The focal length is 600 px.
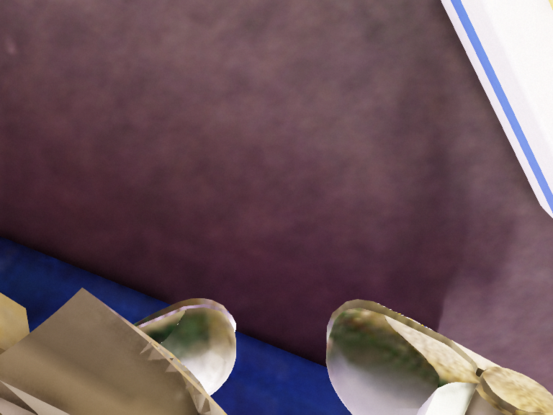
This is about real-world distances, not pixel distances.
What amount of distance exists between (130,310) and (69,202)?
0.215 ft

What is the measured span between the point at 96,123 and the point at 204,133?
54 millimetres

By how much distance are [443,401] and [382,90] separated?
0.715 ft

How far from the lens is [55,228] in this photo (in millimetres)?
319

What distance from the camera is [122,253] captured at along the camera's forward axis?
0.32 metres

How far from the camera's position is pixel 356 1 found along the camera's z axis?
0.878ft

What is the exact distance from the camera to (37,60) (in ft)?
0.93

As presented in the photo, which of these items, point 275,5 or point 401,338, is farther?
point 275,5

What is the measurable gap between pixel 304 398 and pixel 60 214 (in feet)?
0.53

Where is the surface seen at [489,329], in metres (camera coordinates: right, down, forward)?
(0.119, 0.068, 0.332)

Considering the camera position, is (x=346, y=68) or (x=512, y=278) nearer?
(x=346, y=68)

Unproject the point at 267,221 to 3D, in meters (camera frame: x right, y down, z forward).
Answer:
(-0.005, 0.007, 0.312)

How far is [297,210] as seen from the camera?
309mm

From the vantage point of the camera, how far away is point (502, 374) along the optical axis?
0.09 meters

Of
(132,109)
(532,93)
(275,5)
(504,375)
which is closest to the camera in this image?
(504,375)

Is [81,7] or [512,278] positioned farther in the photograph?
[512,278]

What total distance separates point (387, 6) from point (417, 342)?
0.21m

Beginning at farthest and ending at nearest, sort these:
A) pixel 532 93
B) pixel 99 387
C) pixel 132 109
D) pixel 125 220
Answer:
1. pixel 125 220
2. pixel 132 109
3. pixel 532 93
4. pixel 99 387

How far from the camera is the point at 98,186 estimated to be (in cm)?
30.8

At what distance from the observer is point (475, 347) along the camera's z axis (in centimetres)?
33.7

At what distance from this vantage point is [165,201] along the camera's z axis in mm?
310

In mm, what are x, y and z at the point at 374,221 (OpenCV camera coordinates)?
(51, 7, 309)

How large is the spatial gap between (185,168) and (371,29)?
0.372 ft
